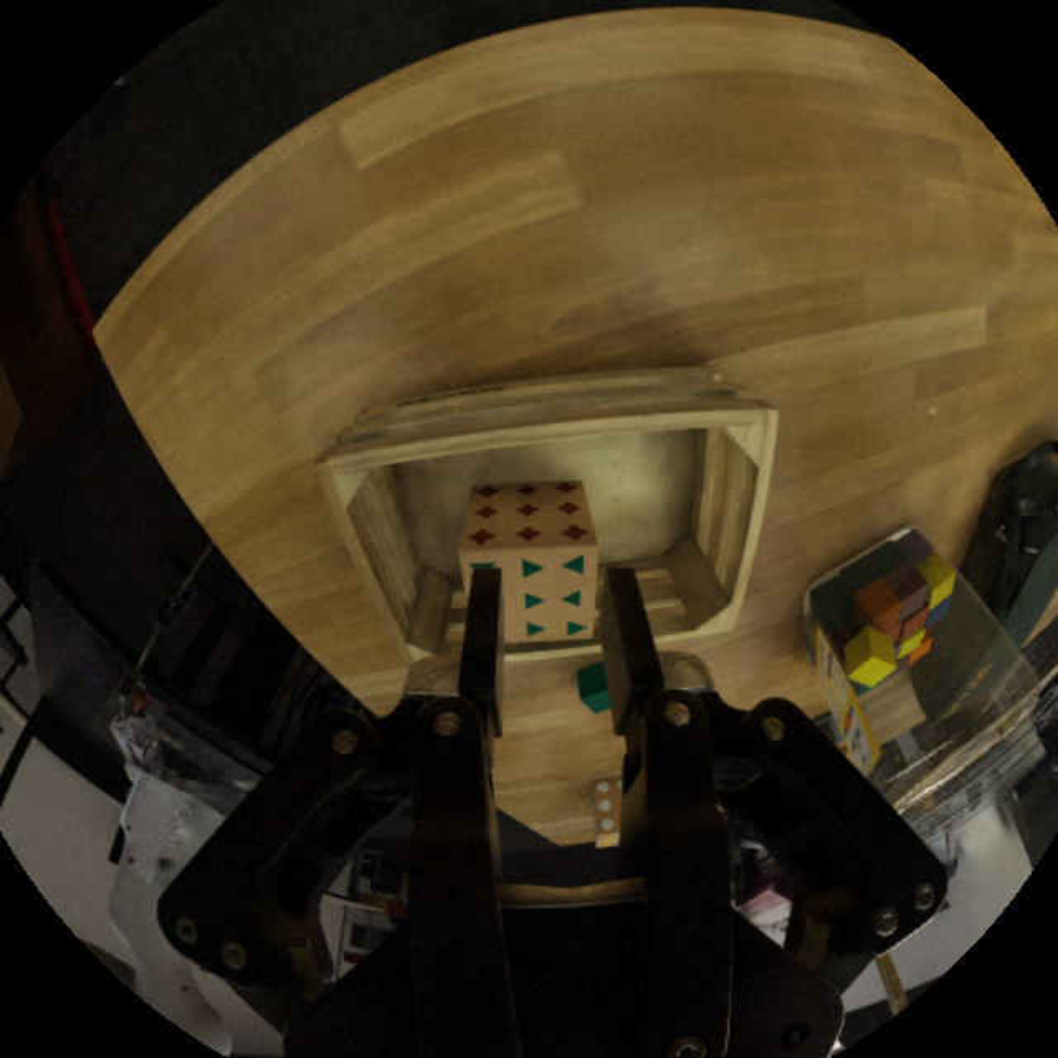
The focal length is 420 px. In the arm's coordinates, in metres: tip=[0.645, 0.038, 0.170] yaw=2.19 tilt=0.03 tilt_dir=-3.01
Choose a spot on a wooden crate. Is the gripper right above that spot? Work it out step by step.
Wooden crate: pixel (640, 442)
Spot straight below the gripper: (539, 448)
Offset right in the image ~ 0.048 m
Offset up in the image ~ 0.003 m
Image right, in the arm's axes = (cos(yaw), sin(yaw)) = (cos(2.19), sin(2.19)) = (-0.580, 0.814)
Image up, in the arm's axes = (-sin(yaw), cos(yaw)) = (-0.814, -0.580)
Move = offset right * image right + offset up * image up = 0.048 * (-0.580, 0.814) + 0.003 * (-0.814, -0.580) = (-0.030, 0.037) m
Target = tip + move = (0.645, 0.038) + (-0.030, 0.037) = (0.615, 0.075) m
Length of the move = sqrt((-0.030)**2 + 0.037**2) = 0.048 m
Lined up (within 0.02 m)? 0.048 >= 0.02, so no
